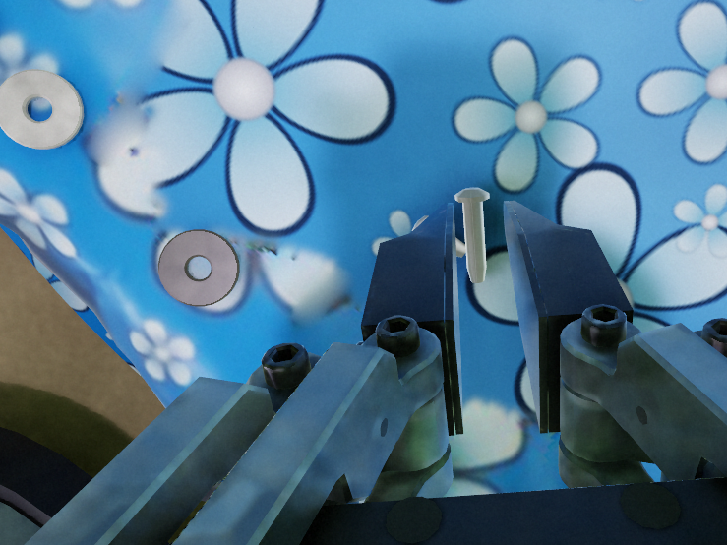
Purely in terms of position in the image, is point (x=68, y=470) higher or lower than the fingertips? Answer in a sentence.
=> In the image, point (x=68, y=470) appears lower than the fingertips.
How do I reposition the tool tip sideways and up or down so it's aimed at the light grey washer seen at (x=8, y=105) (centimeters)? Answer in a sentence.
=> Lining the jaws up with the light grey washer seen at (x=8, y=105) requires a translation of 10.6 cm left and 2.2 cm up.
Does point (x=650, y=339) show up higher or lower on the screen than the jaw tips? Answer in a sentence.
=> In the photo, point (x=650, y=339) appears lower than the jaw tips.
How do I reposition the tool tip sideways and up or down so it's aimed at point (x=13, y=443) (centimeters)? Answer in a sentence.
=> Lining the jaws up with point (x=13, y=443) requires a translation of 27.4 cm left and 21.4 cm down.
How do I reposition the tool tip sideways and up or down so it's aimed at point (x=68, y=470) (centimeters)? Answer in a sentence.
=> Lining the jaws up with point (x=68, y=470) requires a translation of 24.4 cm left and 23.4 cm down.
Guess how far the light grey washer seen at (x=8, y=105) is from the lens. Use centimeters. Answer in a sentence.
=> The distance from the camera to the light grey washer seen at (x=8, y=105) is 13.5 cm.
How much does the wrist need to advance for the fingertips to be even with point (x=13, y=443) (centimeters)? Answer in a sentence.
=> The remaining forward travel before the fingers are even with point (x=13, y=443) is 14.9 cm.
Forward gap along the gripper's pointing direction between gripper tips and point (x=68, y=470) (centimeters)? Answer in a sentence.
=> The forward offset of point (x=68, y=470) from the gripper's fingertips along the tool axis is 14.6 cm.
